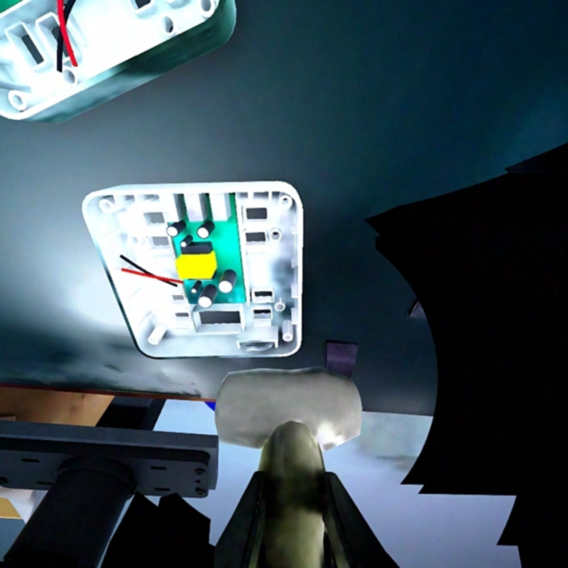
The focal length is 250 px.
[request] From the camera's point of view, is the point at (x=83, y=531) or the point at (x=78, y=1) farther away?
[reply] the point at (x=83, y=531)
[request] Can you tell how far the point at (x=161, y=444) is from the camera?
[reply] 232 mm
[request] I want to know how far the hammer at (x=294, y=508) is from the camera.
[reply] 81 mm
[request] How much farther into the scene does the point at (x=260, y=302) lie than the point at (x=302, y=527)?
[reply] 75 mm
